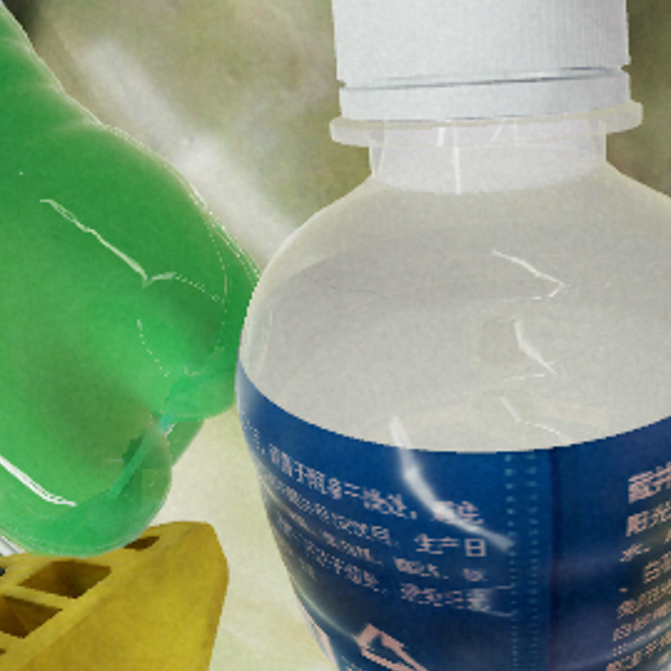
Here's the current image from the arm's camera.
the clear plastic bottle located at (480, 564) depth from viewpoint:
4.9 centimetres
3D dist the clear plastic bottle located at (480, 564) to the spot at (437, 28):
4.5 centimetres
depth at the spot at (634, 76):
8.3 centimetres
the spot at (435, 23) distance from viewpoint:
4.6 centimetres
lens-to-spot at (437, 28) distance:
4.7 centimetres
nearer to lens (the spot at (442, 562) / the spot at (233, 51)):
the spot at (442, 562)
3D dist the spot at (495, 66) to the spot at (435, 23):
0.6 centimetres
